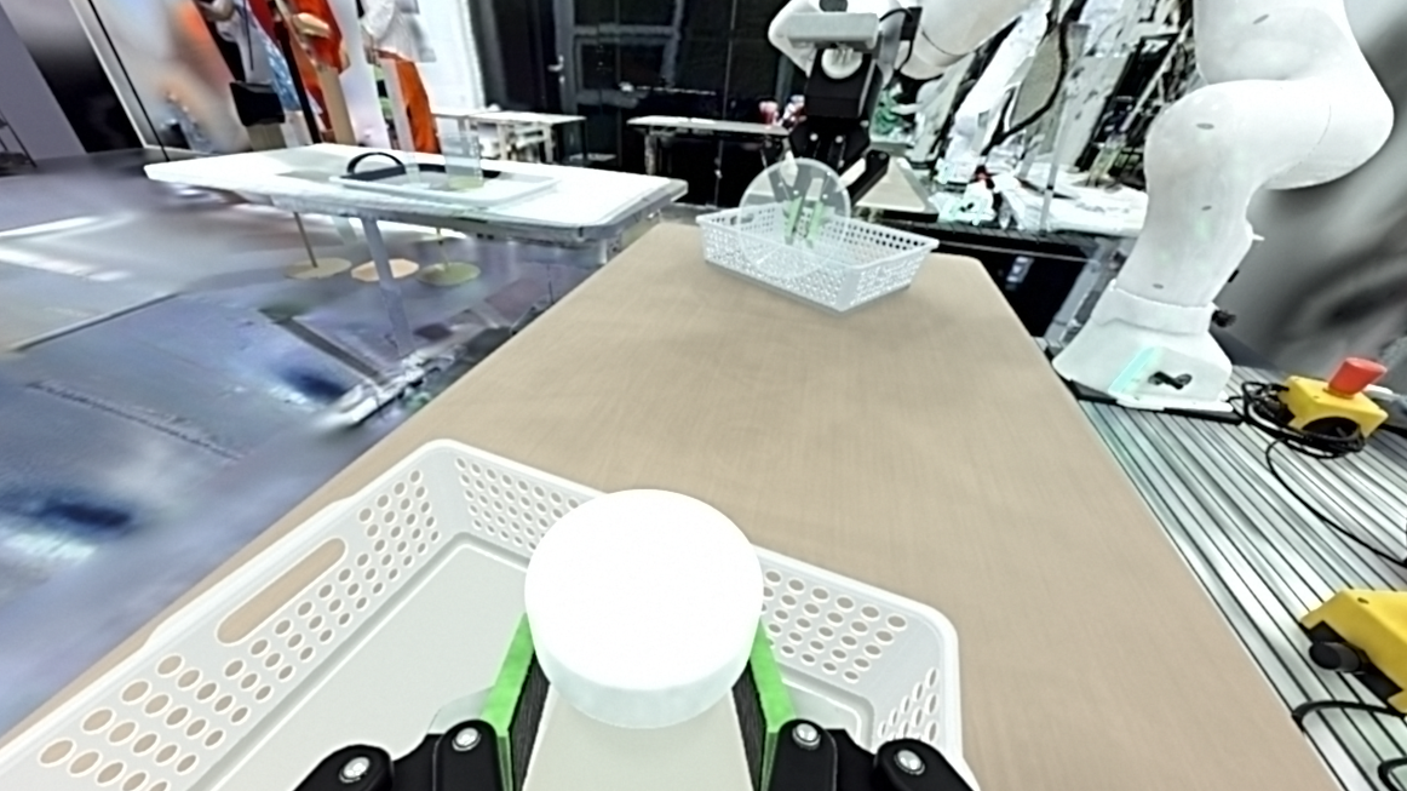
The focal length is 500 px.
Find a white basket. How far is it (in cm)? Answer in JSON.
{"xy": [430, 619], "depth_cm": 28.8}
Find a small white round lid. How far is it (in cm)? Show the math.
Position in the image: (652, 597)
Opposite edges: (644, 490), (644, 728)
Size in pixels = 728 - 490 = 238 px
True size: about 5.5 cm
Distance from the camera = focal length * true size / size in pixels = 500 * 5.5 / 238 = 11.6 cm
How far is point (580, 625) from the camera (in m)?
0.10
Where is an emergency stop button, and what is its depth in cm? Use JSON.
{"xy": [1382, 628], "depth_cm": 39.2}
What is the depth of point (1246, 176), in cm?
56.8
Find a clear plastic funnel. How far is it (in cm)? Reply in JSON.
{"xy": [775, 251], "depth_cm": 49.0}
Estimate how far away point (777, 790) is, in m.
0.09
